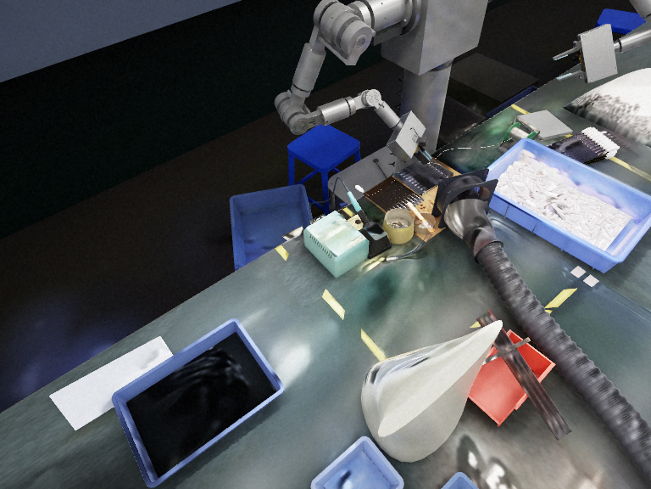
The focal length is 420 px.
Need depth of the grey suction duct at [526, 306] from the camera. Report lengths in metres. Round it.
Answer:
Around 1.1 m
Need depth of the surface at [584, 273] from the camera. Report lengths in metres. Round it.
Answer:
Around 1.2 m
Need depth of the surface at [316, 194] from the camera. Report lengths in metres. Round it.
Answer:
Around 2.5 m
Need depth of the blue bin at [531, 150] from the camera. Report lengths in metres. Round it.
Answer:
Around 1.4 m
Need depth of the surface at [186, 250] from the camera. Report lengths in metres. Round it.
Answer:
Around 2.3 m
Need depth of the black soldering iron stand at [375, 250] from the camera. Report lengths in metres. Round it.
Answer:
Around 1.2 m
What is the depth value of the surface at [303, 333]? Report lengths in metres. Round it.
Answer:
Around 1.1 m
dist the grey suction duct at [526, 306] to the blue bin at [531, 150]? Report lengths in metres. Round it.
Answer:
Around 0.7 m
